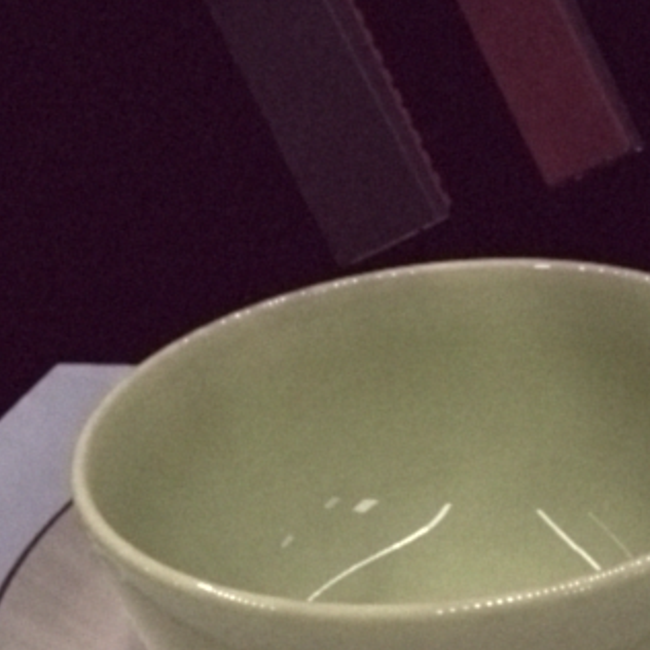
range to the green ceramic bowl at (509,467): 28 cm
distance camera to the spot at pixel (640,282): 25 cm
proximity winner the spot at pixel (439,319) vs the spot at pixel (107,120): The spot at pixel (439,319)
